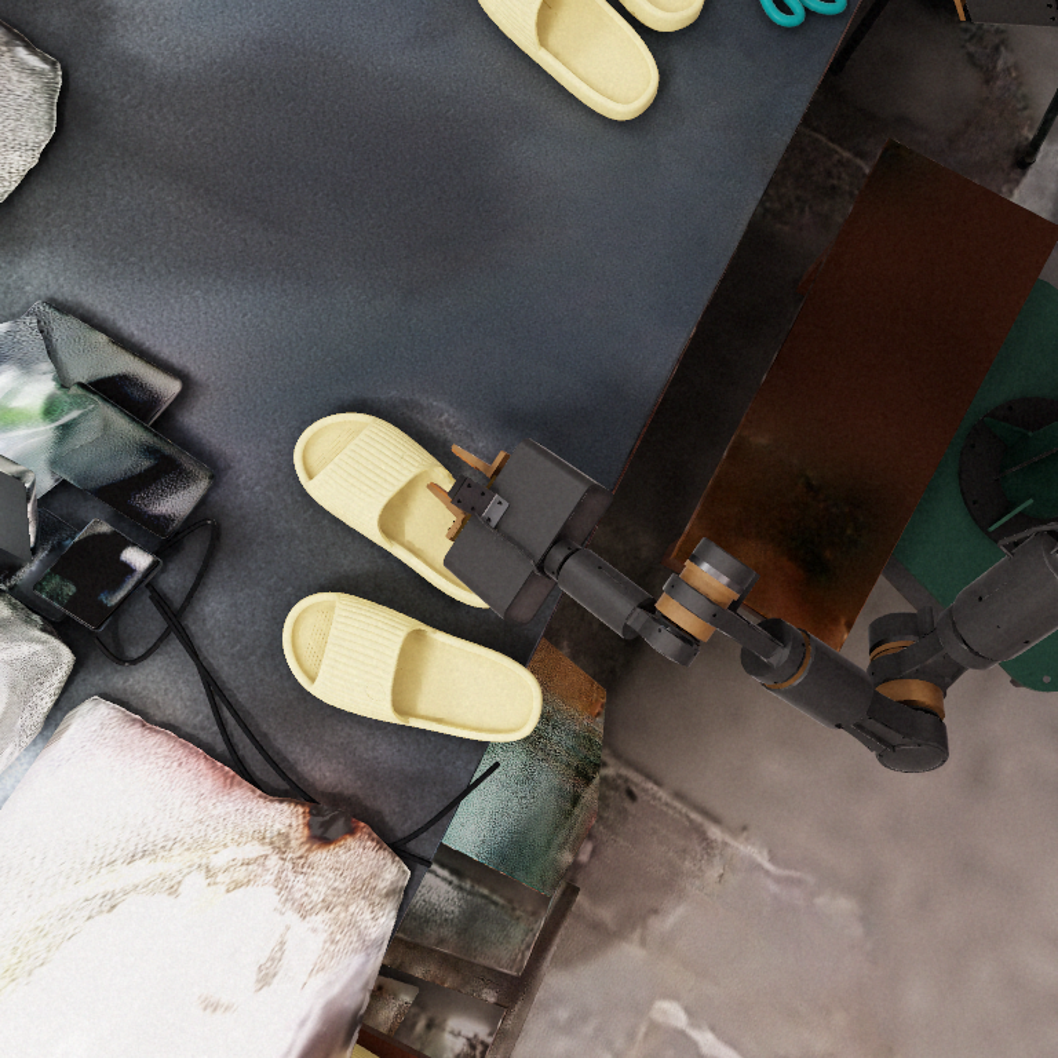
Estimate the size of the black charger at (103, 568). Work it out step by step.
Physical span ≈ 8.8 cm
Endpoints: (64, 612), (130, 539)
Span in pixels = sqrt((130 - 64)^2 + (612 - 539)^2) = 98 px
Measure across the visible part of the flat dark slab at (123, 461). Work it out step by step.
Physical span ≈ 8.5 cm
Endpoints: (98, 499), (148, 426)
Span in pixels = sqrt((148 - 98)^2 + (499 - 426)^2) = 88 px
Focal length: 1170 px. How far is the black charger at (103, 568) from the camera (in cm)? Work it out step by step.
Distance from the camera = focal length * physical span / span in pixels = 1170 * 8.8 / 98 = 105.1 cm
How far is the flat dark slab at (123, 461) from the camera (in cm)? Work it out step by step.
Distance from the camera = focal length * physical span / span in pixels = 1170 * 8.5 / 88 = 113.0 cm
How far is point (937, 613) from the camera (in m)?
1.828
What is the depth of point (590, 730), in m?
1.856
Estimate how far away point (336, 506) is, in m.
1.095
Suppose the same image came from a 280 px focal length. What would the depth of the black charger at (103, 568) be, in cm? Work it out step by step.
Distance from the camera = focal length * physical span / span in pixels = 280 * 8.8 / 98 = 25.1 cm
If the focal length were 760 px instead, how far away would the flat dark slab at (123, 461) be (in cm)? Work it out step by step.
Distance from the camera = focal length * physical span / span in pixels = 760 * 8.5 / 88 = 73.4 cm
